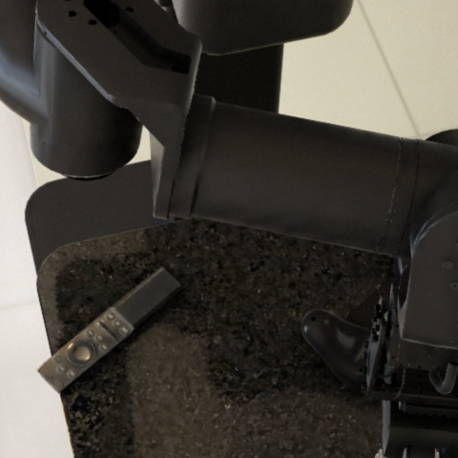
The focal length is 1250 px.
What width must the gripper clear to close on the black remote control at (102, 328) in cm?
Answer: Around 3.4 centimetres
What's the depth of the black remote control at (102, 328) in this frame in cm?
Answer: Around 118.4 centimetres
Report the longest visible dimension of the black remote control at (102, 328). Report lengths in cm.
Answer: Around 16.2 centimetres
